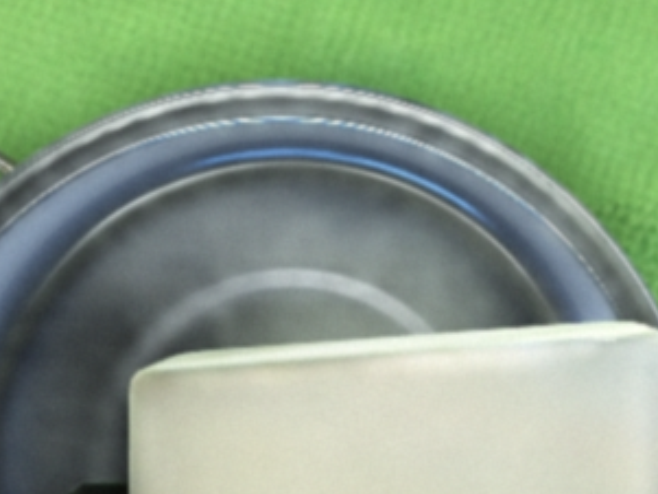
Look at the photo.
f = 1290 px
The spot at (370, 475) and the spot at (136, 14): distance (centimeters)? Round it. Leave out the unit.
10
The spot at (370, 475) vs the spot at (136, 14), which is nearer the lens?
spot at (370, 475)
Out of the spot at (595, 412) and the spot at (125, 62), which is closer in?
spot at (595, 412)
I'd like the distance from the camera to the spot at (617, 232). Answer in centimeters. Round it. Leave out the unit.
18
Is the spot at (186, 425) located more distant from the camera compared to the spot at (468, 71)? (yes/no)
no
